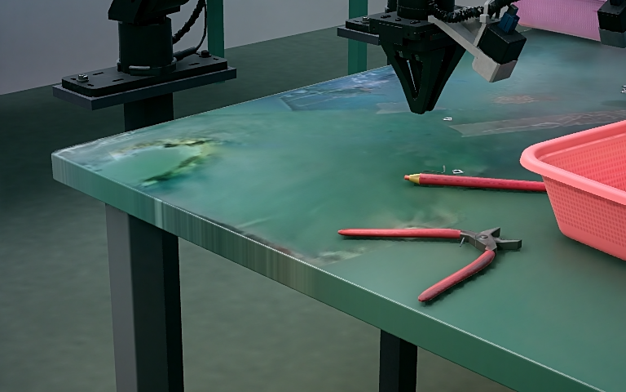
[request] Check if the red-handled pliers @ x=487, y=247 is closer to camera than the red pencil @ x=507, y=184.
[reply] yes
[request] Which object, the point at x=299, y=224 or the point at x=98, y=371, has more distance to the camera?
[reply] It would be the point at x=98, y=371.
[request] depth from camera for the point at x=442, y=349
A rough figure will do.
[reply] The camera is 0.9m from the point at x=442, y=349.
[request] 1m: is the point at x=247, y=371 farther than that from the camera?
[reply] yes
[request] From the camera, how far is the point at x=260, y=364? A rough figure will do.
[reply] About 2.2m.
